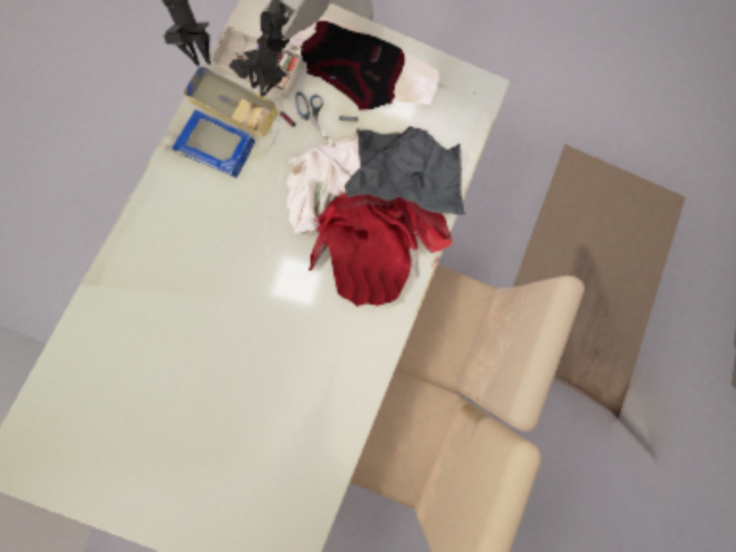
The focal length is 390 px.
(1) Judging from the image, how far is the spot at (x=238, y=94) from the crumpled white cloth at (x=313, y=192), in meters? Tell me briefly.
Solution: Roughly 0.42 m in a straight line.
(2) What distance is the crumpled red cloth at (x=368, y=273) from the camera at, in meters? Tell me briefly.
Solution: Maybe 1.17 m.
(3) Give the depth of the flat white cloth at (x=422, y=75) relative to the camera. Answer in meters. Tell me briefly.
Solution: That's 1.31 m.
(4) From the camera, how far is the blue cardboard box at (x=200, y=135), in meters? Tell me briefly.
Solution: It's about 1.26 m away.
